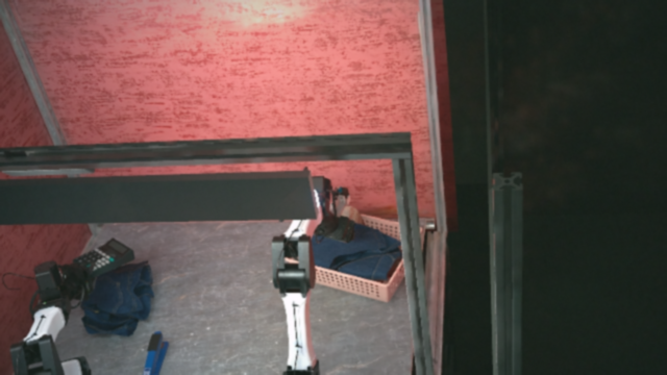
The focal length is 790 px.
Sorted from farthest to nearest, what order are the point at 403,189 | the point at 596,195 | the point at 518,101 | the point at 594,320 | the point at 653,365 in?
the point at 596,195, the point at 518,101, the point at 594,320, the point at 653,365, the point at 403,189

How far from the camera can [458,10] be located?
3293mm

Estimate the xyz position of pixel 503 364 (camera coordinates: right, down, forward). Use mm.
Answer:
(282, 292, 1306)

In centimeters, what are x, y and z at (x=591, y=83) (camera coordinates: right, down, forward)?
(71.4, -28.7, 218.3)

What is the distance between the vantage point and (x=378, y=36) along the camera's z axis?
85.56 inches

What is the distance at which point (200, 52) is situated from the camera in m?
2.27

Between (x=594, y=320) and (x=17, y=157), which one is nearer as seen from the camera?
(x=17, y=157)

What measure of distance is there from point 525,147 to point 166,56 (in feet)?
3.58

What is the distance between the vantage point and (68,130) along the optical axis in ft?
8.34

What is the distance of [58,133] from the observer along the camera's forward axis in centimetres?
251.9

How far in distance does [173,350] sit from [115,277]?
331 millimetres

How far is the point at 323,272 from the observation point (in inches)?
90.58

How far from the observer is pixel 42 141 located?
2.48 m

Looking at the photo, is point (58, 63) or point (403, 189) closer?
point (403, 189)

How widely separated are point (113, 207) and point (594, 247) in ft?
5.03

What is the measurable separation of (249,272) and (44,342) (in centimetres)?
78.0

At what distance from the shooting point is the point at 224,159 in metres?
1.25
